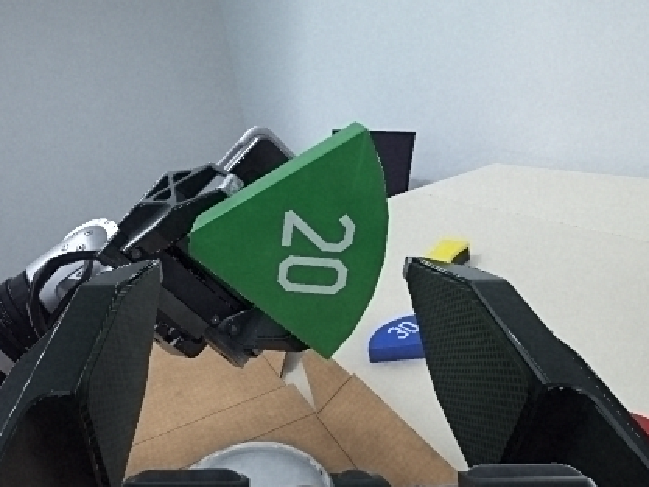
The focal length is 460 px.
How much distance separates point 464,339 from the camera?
0.287ft

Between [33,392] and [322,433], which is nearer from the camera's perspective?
[33,392]

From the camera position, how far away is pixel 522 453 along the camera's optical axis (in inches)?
2.92

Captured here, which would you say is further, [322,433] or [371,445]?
[322,433]

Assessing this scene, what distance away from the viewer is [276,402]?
0.384m

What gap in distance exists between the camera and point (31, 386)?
0.057 meters

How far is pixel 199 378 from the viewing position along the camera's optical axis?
1.409 ft

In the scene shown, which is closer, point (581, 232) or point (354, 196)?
point (354, 196)

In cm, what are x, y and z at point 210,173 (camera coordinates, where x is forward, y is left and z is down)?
(13.7, 3.5, -2.1)

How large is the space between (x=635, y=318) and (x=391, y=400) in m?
0.231

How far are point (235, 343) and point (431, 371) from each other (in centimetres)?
10.8

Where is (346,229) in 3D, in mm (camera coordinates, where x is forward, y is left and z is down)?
(115, -5, -3)

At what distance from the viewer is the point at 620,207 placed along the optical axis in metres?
0.696

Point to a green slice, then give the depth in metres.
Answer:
[285,257], 0.115 metres

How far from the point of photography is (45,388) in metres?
0.057

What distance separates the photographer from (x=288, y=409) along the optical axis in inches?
14.68

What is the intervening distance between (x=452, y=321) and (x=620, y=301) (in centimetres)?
45.3

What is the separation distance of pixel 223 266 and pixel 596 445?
8.0 cm
